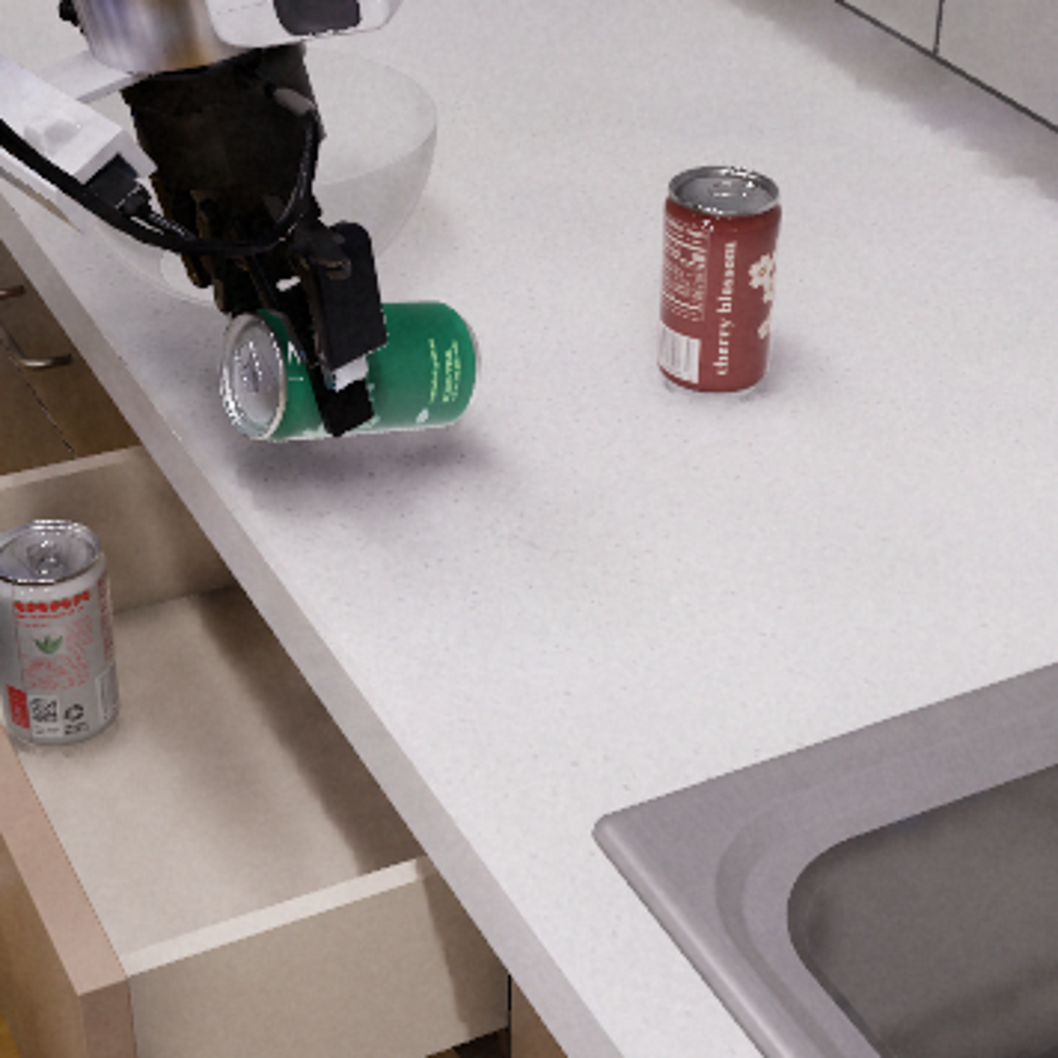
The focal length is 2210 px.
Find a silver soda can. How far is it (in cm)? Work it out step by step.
Position in the image: (43, 563)
Edge pixels: (37, 520), (70, 748)
Size in the image = sqrt((70 - 37)**2 + (748 - 520)**2) = 230 px
Physical size ~ 11.4 cm
Depth = focal length * physical size / size in the image = 2210 * 11.4 / 230 = 109.5 cm
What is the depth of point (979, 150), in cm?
138.7
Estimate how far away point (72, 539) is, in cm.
107.4
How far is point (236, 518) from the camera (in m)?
0.986
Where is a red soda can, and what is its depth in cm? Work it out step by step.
Position in the image: (741, 212)
Edge pixels: (712, 400), (724, 166)
Size in the image = sqrt((724 - 712)**2 + (400 - 166)**2) = 234 px
Physical size ~ 11.5 cm
Depth = focal length * physical size / size in the image = 2210 * 11.5 / 234 = 108.6 cm
